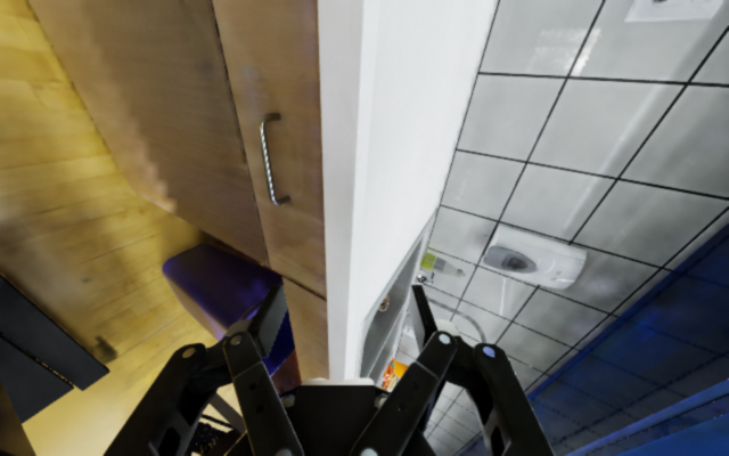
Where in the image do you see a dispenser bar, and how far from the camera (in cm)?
[505, 259], 67.9 cm

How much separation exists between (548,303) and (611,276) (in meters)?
0.197

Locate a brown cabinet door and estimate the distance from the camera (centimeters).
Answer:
(129,53), 33.4 centimeters

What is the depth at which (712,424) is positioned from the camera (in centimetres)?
37.5

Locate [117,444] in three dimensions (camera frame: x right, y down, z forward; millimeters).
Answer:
(-80, 70, 71)

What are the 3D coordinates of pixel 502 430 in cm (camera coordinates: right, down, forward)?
(5.0, 7.2, 7.9)

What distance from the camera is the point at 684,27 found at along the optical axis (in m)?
0.422

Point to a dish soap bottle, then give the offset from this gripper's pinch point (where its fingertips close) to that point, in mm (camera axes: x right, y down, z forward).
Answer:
(442, 265), offset (310, 101, 675)

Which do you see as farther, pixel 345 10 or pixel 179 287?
pixel 179 287

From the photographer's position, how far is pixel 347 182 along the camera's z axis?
0.666ft

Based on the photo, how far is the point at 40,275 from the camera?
0.597 m

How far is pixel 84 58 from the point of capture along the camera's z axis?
414mm

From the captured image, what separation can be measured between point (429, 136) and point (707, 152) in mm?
635

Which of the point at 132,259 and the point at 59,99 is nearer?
the point at 59,99

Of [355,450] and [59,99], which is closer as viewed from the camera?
[355,450]

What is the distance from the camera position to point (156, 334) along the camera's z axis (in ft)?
2.985

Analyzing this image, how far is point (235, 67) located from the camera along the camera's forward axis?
24.5 centimetres

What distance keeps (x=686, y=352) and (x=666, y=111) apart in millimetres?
536

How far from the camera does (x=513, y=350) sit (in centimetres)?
95.0

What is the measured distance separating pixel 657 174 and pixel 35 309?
155.7 centimetres
